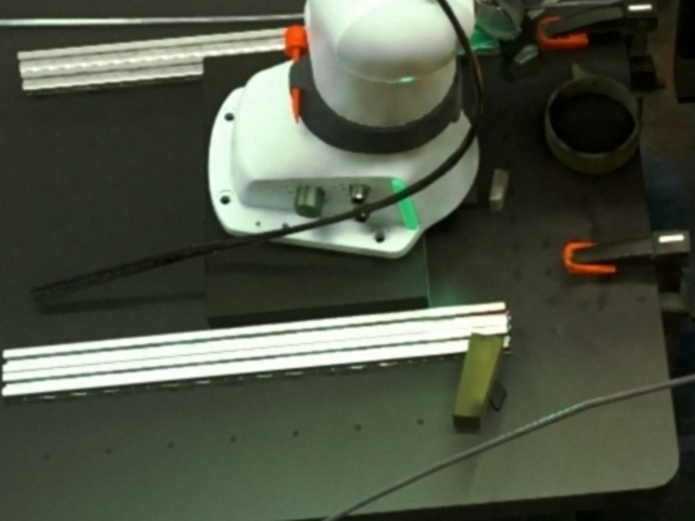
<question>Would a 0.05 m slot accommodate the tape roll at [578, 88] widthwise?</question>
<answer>No</answer>
